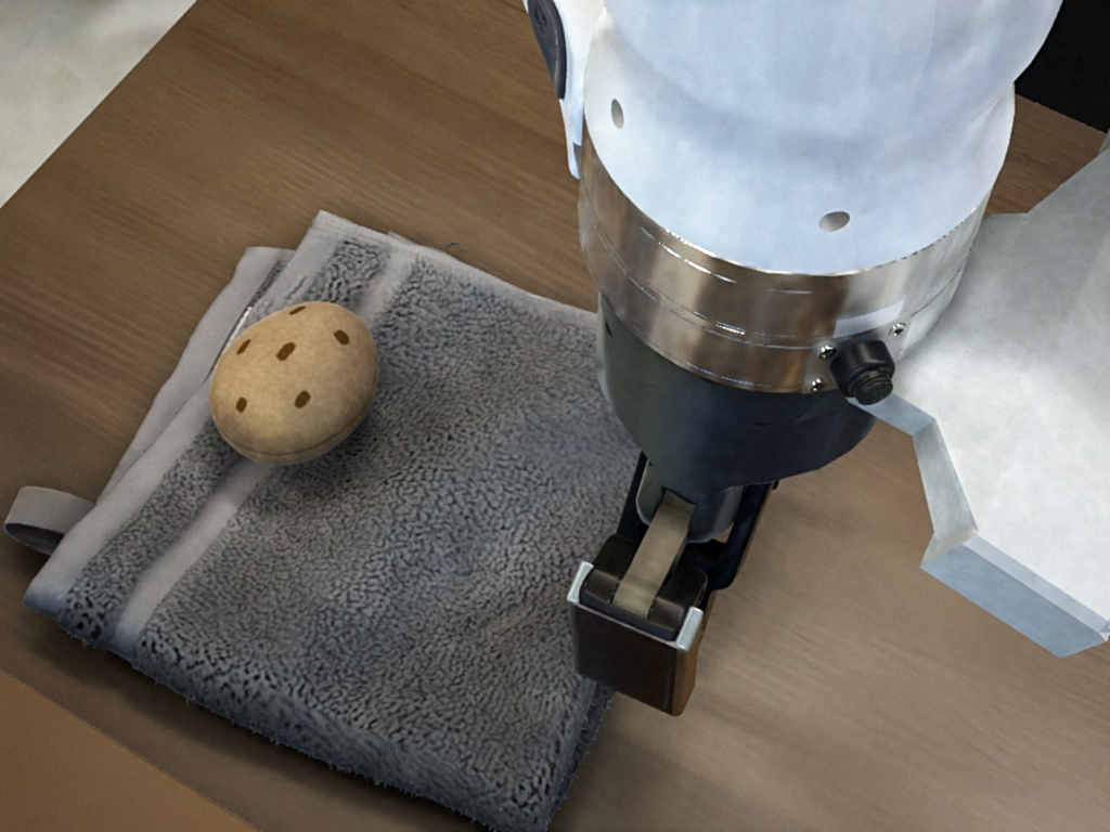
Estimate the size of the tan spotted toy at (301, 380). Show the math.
Actual span ≈ 5.5 cm
Endpoints: (221, 434), (371, 334)
Span in pixels = √((371 − 221)² + (434 − 334)²) = 180 px
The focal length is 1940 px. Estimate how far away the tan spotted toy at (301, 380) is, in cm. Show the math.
Distance = focal length × actual span / span in pixels = 1940 × 5.5 / 180 = 59.3 cm
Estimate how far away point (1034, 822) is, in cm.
56.5
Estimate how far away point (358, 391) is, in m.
0.583
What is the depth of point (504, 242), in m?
0.671
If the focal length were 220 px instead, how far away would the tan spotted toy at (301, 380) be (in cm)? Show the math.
Distance = focal length × actual span / span in pixels = 220 × 5.5 / 180 = 6.7 cm
